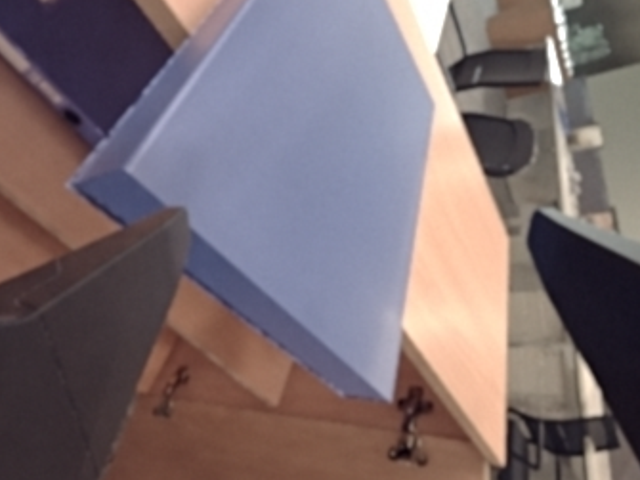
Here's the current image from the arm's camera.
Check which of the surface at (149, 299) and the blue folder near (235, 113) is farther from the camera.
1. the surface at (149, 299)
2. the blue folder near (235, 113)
2. the blue folder near (235, 113)
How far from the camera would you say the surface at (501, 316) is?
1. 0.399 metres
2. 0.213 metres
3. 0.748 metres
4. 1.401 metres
3. 0.748 metres
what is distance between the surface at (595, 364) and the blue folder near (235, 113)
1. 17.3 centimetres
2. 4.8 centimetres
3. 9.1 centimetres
1. 17.3 centimetres
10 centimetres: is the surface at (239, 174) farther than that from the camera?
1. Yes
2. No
1. Yes
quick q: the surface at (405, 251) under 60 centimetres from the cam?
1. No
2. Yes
2. Yes
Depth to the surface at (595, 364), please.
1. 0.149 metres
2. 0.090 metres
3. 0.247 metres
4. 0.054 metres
2. 0.090 metres
